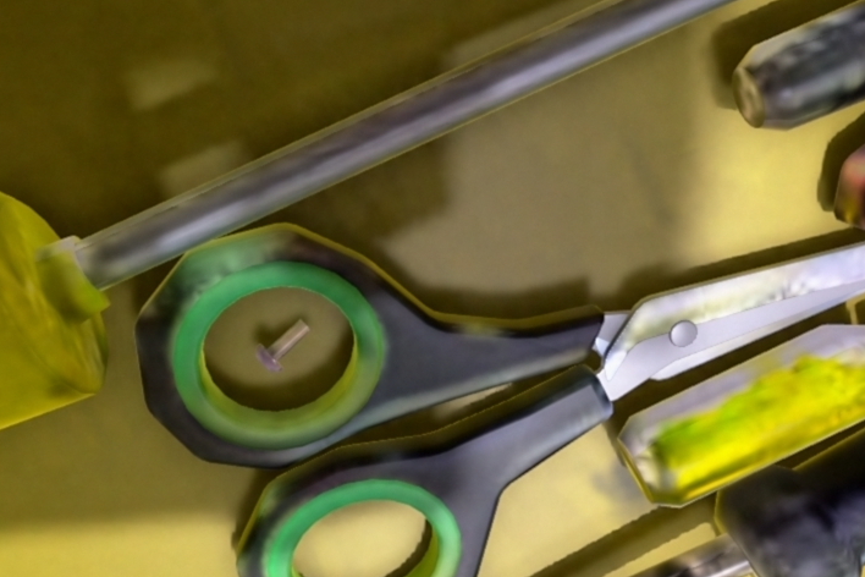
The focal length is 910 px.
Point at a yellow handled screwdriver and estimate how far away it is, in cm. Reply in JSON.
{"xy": [836, 378], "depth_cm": 12.9}
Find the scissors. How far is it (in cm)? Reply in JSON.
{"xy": [423, 468], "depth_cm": 13.6}
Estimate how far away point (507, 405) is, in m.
0.138
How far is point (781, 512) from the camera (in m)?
0.132
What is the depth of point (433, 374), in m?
0.131
